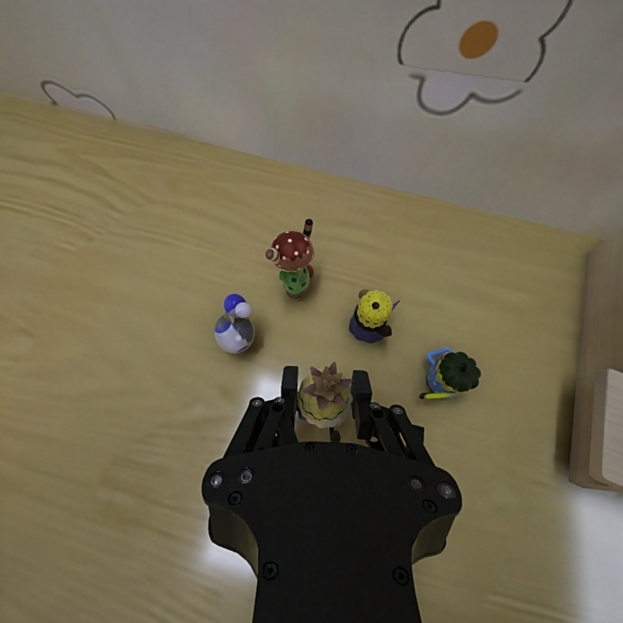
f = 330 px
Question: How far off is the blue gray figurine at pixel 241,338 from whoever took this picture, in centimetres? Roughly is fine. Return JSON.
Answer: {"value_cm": 22}

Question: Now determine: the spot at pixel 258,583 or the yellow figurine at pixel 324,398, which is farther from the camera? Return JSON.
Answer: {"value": "yellow figurine at pixel 324,398"}

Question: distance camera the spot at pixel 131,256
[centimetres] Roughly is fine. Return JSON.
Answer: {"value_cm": 28}

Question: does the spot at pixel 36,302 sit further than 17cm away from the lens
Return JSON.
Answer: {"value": true}

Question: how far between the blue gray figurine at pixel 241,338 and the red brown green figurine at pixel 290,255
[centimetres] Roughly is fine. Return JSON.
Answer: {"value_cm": 6}

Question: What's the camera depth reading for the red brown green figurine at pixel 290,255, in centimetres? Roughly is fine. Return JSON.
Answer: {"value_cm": 21}

